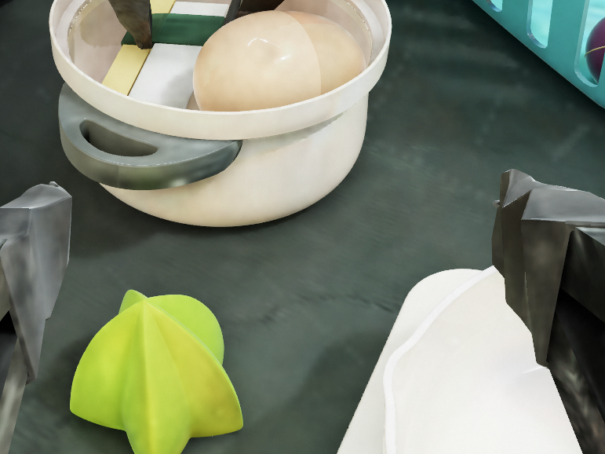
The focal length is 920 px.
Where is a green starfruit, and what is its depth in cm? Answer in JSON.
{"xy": [123, 371], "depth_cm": 23.8}
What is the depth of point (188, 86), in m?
0.307
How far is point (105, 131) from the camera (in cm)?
28.0
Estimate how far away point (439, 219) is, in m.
0.317
